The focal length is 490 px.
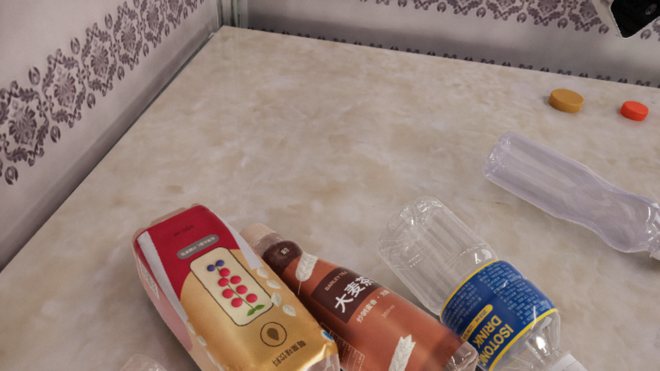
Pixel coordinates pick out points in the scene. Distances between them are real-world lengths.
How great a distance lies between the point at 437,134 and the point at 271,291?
32.4 centimetres

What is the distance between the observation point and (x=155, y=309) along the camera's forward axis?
0.351 meters

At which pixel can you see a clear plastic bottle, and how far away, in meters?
(555, 173), 0.432 meters

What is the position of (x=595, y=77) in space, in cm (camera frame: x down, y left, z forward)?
(-16.9, -41.6, 77.7)

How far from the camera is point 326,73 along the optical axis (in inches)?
25.31

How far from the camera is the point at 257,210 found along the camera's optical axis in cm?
43.6

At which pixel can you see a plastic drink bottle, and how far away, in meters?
(472, 302), 0.309 meters

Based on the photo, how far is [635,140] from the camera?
573 millimetres

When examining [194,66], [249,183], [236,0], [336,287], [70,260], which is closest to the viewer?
[336,287]

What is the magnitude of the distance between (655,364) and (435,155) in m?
0.261

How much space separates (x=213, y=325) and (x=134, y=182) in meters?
0.226

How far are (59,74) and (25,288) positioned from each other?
185mm

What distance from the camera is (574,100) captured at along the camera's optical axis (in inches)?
24.09

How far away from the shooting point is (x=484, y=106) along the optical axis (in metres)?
0.607

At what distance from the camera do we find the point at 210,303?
284 millimetres

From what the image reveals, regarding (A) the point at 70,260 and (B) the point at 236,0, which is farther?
(B) the point at 236,0

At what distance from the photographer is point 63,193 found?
1.494 feet

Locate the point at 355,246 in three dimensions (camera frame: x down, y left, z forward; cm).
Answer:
(5.1, -2.1, 41.2)

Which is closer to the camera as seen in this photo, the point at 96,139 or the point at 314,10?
the point at 96,139
